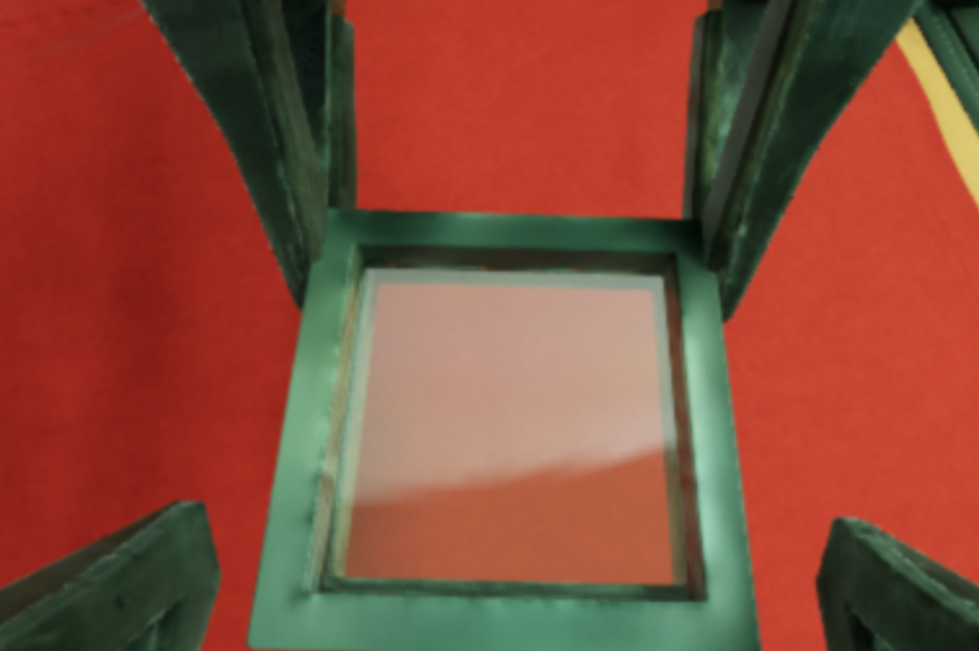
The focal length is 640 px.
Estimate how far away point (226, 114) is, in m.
0.091
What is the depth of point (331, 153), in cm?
11.9
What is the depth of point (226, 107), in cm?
9.1
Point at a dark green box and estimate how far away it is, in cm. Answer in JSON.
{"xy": [564, 360], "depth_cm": 11.0}
